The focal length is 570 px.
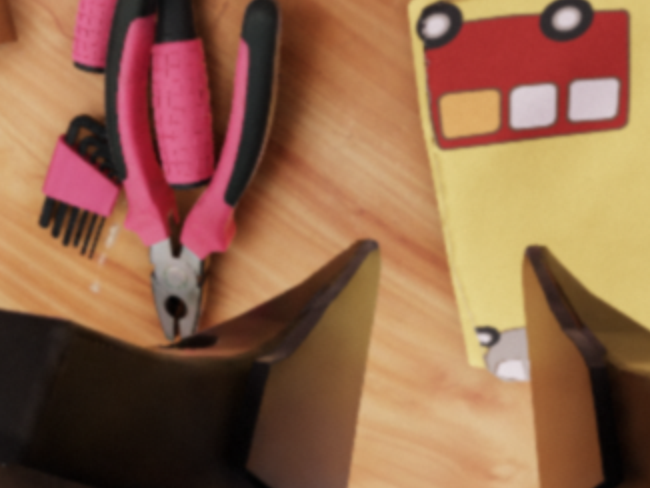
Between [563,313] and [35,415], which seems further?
[563,313]

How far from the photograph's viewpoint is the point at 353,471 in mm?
303

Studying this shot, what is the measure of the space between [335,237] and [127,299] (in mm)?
110

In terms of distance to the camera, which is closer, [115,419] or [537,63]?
[115,419]

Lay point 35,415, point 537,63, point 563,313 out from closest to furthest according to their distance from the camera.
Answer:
1. point 35,415
2. point 563,313
3. point 537,63

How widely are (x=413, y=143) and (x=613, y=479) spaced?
0.569 ft

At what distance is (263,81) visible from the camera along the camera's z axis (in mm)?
192

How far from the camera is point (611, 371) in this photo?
6.6cm

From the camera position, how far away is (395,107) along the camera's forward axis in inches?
8.41

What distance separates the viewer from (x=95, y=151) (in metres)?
0.234

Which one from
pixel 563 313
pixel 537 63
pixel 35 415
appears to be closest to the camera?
pixel 35 415

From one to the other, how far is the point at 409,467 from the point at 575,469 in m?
0.237

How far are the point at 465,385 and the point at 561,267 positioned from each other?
16.5cm

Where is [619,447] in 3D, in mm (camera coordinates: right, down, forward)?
(35, 26, 62)

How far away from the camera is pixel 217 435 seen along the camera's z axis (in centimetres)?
6.5

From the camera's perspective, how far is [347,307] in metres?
0.117

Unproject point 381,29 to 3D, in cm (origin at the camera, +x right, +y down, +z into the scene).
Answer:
(1.8, -7.9, 20.2)

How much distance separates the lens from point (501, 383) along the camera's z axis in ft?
0.869

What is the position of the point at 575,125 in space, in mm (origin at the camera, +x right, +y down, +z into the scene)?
(93, -45, 198)

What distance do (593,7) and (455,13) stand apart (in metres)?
0.051

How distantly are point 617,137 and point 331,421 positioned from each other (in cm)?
16.1

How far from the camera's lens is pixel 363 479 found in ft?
1.001
